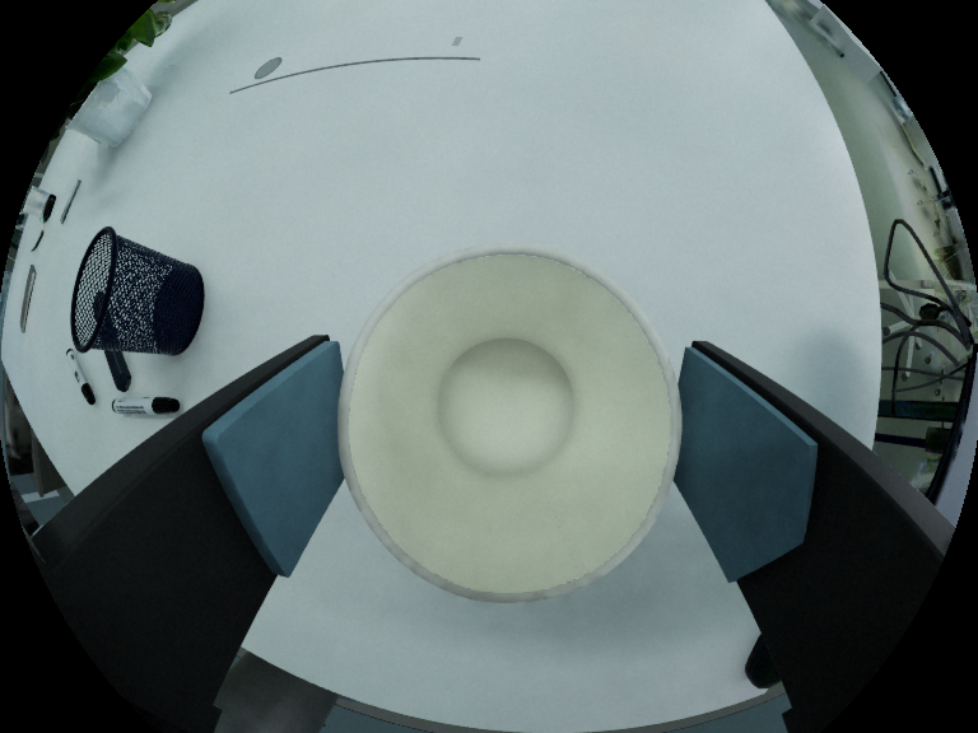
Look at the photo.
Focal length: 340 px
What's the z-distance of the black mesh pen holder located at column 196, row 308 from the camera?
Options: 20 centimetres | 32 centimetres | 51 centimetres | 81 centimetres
20 centimetres
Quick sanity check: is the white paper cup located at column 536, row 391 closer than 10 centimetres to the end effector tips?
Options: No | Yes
Yes
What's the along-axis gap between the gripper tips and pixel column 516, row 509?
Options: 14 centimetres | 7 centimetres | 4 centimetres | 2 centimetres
2 centimetres
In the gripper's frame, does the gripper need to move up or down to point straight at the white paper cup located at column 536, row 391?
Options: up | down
down
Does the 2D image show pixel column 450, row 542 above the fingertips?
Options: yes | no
no
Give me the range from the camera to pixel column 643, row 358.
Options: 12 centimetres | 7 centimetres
7 centimetres
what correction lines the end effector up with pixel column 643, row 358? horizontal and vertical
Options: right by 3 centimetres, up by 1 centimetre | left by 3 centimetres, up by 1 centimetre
right by 3 centimetres, up by 1 centimetre
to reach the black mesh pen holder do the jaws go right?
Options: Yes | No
No
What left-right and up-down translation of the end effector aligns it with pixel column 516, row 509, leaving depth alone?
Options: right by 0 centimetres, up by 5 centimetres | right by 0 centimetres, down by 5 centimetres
right by 0 centimetres, down by 5 centimetres
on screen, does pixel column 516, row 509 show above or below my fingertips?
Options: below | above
below
